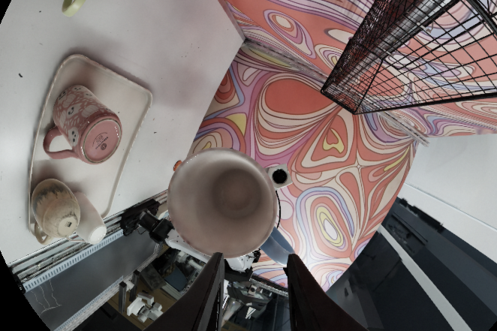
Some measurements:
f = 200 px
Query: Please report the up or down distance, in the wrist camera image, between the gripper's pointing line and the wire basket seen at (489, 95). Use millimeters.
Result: up by 89mm
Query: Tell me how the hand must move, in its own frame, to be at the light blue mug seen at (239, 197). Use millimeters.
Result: left by 21mm; down by 55mm; forward by 131mm
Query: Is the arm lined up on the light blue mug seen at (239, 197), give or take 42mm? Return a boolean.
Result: false
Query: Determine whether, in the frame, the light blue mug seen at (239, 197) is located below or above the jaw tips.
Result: above
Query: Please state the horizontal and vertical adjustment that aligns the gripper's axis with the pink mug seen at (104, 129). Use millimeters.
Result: left by 216mm; up by 25mm
